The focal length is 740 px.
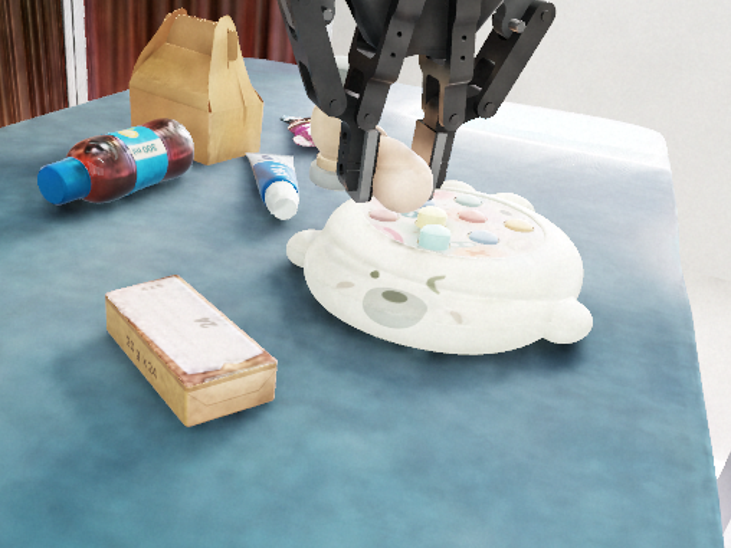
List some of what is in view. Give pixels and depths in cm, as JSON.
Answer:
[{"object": "cardboard gable box", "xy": [187, 78], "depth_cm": 76.4}, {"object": "mallet", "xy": [402, 186], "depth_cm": 35.8}, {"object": "drink bottle", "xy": [131, 161], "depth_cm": 63.3}]

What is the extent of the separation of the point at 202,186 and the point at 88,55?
1089 millimetres

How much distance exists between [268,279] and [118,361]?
150 millimetres

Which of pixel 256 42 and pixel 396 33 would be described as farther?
pixel 256 42

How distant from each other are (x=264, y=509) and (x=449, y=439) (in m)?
0.117

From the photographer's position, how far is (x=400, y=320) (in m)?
0.474

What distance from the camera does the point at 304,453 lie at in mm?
378

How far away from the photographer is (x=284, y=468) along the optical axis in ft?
1.199

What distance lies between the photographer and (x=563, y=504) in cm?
37.0

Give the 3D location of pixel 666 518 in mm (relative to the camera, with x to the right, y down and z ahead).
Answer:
(150, 122, 371)

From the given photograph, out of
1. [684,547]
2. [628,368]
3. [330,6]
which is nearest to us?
[330,6]

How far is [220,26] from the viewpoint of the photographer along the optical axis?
743 millimetres

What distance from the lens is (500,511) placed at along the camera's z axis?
1.178 ft

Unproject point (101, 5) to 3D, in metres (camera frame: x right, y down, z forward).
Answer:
(-0.561, -0.570, 1.577)

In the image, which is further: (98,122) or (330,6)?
(98,122)

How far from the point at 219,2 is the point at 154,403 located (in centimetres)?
134.0

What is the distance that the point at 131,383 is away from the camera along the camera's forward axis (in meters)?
0.412

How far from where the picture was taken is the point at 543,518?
0.359 m
